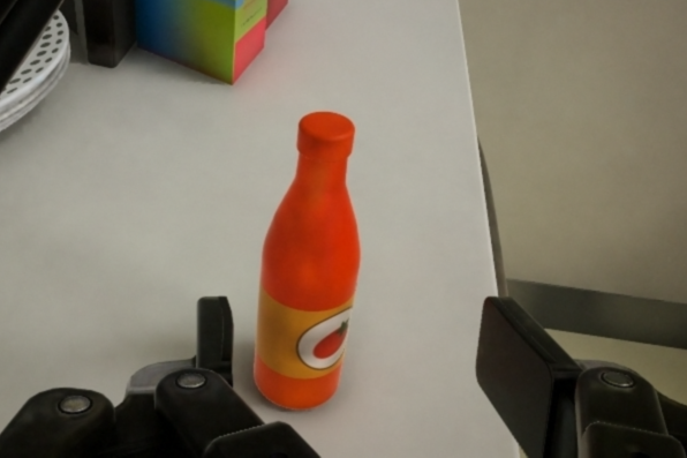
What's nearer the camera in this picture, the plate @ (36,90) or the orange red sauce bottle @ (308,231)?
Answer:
the orange red sauce bottle
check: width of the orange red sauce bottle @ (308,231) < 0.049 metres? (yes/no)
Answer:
yes
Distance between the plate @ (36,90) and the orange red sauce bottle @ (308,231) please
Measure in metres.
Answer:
0.237 metres
